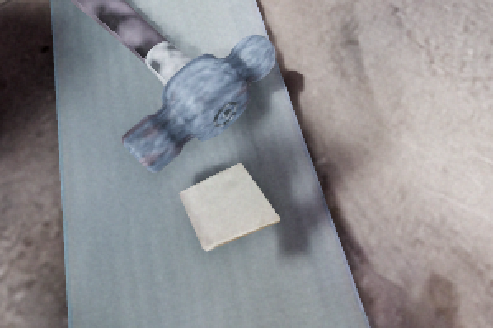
> Quick check: width of the small cream square slab?
About 3.7 cm.
> How far from the camera would you say the ball peen hammer is?
15.8 cm.
